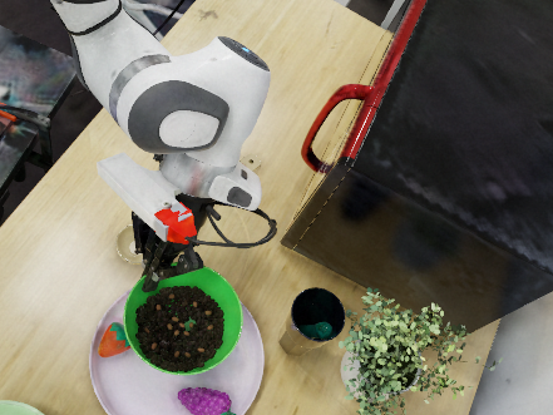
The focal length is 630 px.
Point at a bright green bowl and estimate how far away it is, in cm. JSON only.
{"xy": [207, 287], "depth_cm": 90.6}
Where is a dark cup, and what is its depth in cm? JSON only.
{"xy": [316, 299], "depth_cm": 90.3}
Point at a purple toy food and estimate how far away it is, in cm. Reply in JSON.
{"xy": [210, 401], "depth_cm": 85.9}
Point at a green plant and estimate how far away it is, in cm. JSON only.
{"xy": [373, 361], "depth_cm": 82.8}
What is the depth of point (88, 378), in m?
0.877
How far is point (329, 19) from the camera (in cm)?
127.4
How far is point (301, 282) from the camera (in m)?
1.016
